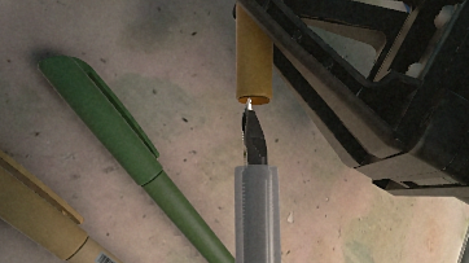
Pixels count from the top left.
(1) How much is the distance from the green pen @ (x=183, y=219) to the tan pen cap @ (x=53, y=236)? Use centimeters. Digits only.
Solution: 5.0
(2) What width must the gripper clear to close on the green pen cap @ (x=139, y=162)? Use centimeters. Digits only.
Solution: 1.8
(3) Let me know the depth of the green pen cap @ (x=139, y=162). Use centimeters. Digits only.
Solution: 15.4
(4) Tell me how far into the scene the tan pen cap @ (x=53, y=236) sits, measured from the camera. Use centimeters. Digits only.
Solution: 13.4
